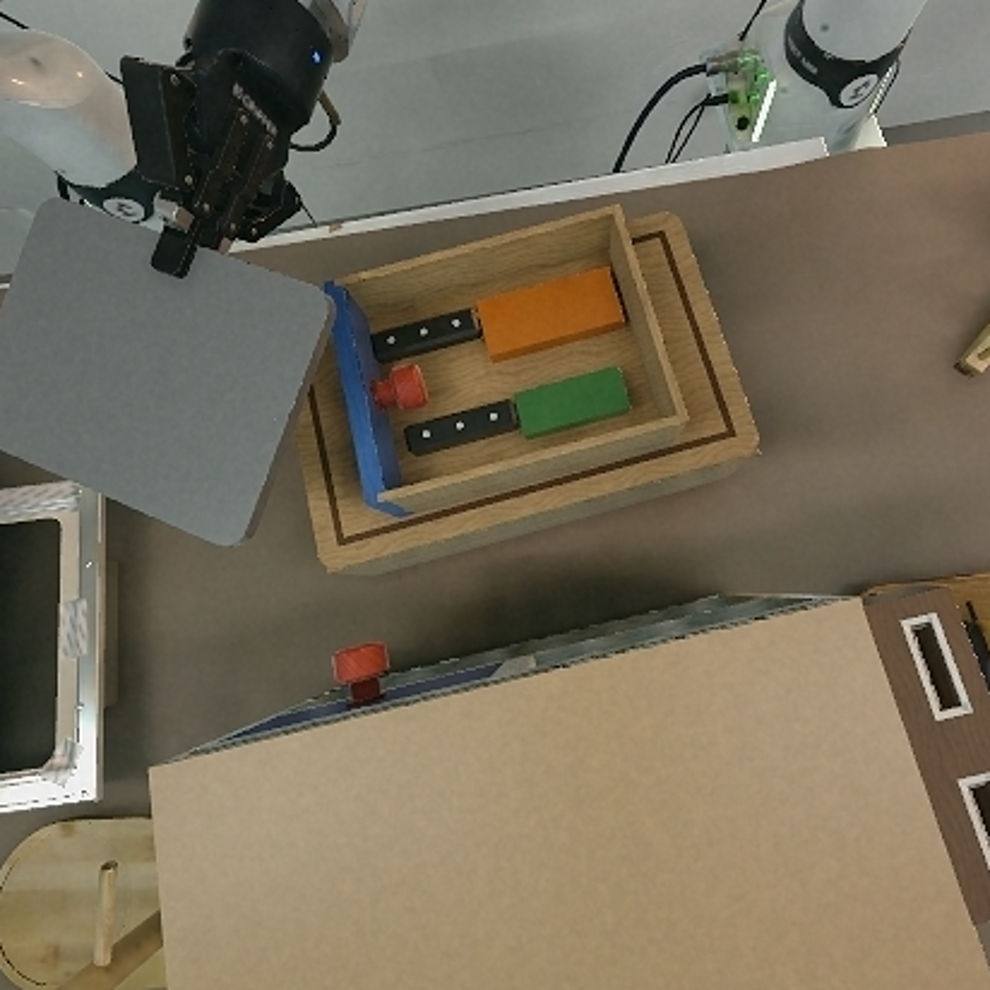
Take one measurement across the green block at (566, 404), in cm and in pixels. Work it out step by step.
Real size ≈ 7.8 cm
Endpoints: (519, 417), (624, 389)
Size in the image = √((624 - 519)² + (417 - 389)²) = 109 px
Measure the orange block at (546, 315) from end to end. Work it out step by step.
Real size ≈ 10.3 cm
Endpoints: (483, 332), (617, 297)
Size in the image = √((617 - 483)² + (332 - 297)²) = 138 px
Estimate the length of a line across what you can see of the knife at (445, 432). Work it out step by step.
Real size ≈ 8.3 cm
Endpoints: (406, 443), (518, 413)
Size in the image = √((518 - 406)² + (443 - 413)²) = 116 px
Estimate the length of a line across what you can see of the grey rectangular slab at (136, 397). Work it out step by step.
Real size ≈ 14.1 cm
Endpoints: (100, 493), (181, 278)
Size in the image = √((181 - 100)² + (493 - 278)²) = 230 px
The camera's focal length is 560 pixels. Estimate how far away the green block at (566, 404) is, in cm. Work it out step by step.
Distance = focal length × real size / size in the image = 560 × 7.8 / 109 = 40.1 cm
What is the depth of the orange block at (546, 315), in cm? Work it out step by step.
Distance = focal length × real size / size in the image = 560 × 10.3 / 138 = 41.8 cm
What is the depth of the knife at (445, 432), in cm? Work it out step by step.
Distance = focal length × real size / size in the image = 560 × 8.3 / 116 = 40.1 cm
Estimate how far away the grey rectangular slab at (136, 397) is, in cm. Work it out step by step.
Distance = focal length × real size / size in the image = 560 × 14.1 / 230 = 34.3 cm
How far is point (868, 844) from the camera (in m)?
0.26
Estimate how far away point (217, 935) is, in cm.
27.2
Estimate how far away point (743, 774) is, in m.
0.27
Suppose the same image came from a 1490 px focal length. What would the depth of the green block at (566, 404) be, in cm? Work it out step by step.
Distance = focal length × real size / size in the image = 1490 × 7.8 / 109 = 106.6 cm
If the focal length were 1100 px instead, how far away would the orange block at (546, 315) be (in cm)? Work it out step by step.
Distance = focal length × real size / size in the image = 1100 × 10.3 / 138 = 82.1 cm
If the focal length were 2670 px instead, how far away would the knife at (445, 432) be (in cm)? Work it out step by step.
Distance = focal length × real size / size in the image = 2670 × 8.3 / 116 = 191.0 cm
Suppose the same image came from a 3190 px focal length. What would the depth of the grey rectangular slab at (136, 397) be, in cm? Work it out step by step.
Distance = focal length × real size / size in the image = 3190 × 14.1 / 230 = 195.6 cm
